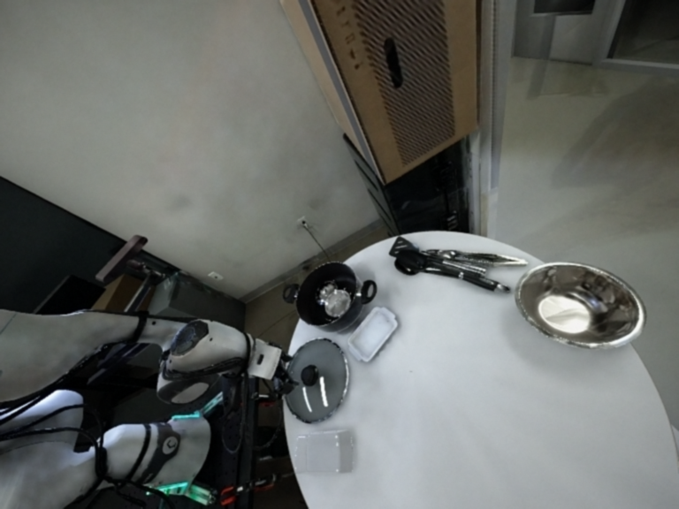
the black kitchen utensil at x=407, y=255 distance to camera:
0.80 metres
the spot at pixel x=465, y=306 vs the translucent plastic container at x=326, y=454 farther:
the spot at pixel x=465, y=306
the slotted turner at x=439, y=261 depth value:
0.74 metres
the spot at pixel x=169, y=334 z distance from camera:
0.49 metres
camera depth of the white rectangular dish at x=364, y=347:
0.72 metres
the white rectangular dish at x=364, y=347 → the spot at pixel x=171, y=224 length:
1.54 metres
